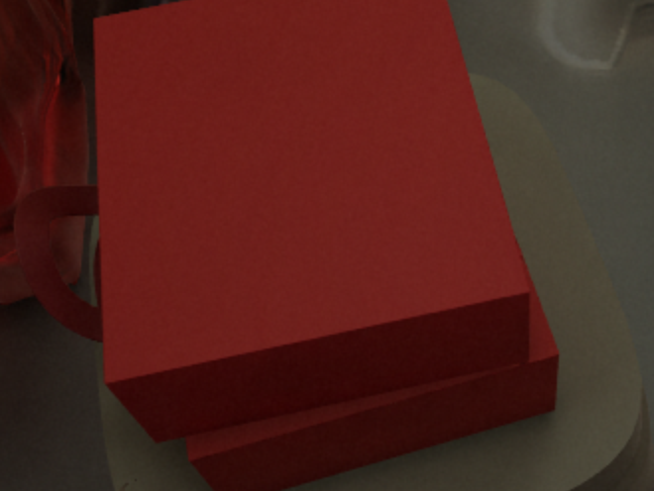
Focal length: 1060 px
3D distance between the red gift box at x=492, y=400 and the point at x=191, y=107 (millimetres)	161
the red gift box at x=492, y=400 camera range (millimetres)	412
measured depth of the point at x=506, y=396 (millimetres)	412
the point at x=28, y=107 depth value (millimetres)	711
depth to the point at x=555, y=171 (millimetres)	495
the point at x=183, y=349 distance from lens (millimetres)	351
the point at x=314, y=234 camera depth (millimetres)	365
Euclidean the point at x=506, y=396–the point at x=387, y=145 (millimetres)	112
